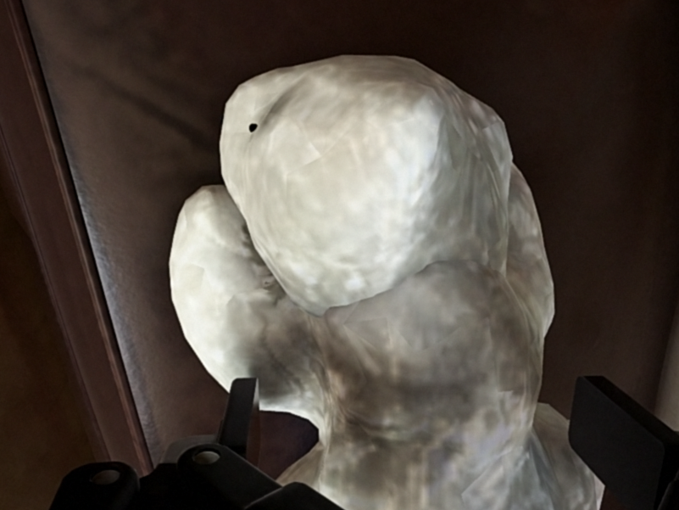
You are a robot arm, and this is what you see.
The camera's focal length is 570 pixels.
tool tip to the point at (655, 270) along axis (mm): 136
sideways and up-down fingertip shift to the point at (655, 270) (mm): right by 154 and up by 2
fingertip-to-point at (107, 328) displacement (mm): left by 96, up by 10 and forward by 22
